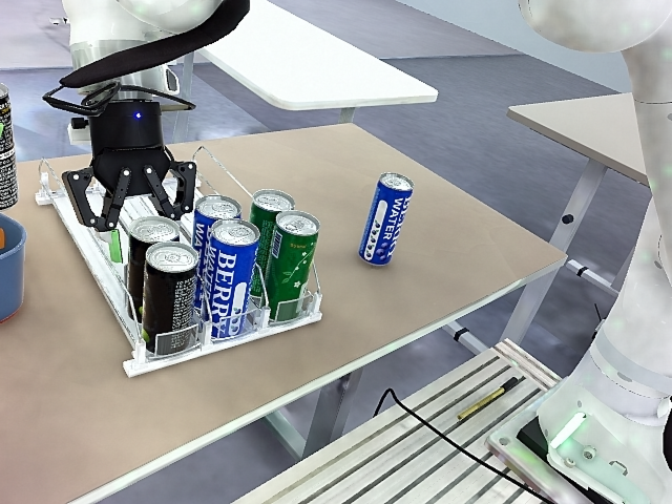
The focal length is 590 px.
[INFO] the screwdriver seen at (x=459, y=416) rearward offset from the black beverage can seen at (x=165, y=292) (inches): 10.5
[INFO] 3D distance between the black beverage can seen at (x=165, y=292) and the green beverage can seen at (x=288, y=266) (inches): 5.8
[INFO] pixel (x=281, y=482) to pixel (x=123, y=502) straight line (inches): 36.4
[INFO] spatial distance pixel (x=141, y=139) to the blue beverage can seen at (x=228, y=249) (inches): 5.7
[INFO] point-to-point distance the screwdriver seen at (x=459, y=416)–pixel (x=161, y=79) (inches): 23.6
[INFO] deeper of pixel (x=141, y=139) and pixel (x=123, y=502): pixel (x=123, y=502)
